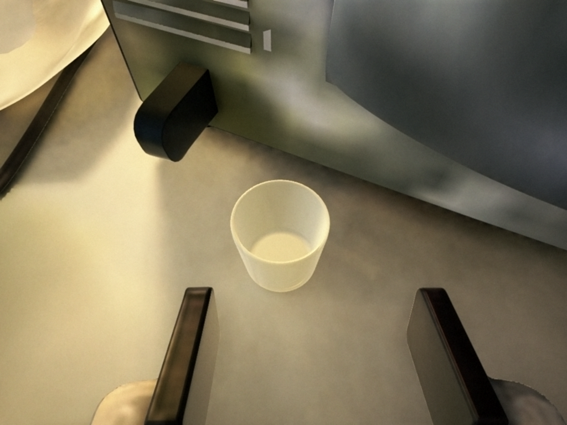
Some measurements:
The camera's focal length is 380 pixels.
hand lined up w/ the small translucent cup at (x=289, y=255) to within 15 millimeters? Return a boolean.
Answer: false
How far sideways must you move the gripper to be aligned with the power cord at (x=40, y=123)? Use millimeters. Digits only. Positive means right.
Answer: -153
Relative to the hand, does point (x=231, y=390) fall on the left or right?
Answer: left
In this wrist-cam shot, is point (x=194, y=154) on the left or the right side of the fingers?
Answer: left
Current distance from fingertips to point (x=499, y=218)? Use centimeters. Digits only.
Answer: 10.1
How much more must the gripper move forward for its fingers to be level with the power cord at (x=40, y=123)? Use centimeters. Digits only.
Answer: 13.7
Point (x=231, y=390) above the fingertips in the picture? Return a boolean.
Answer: false
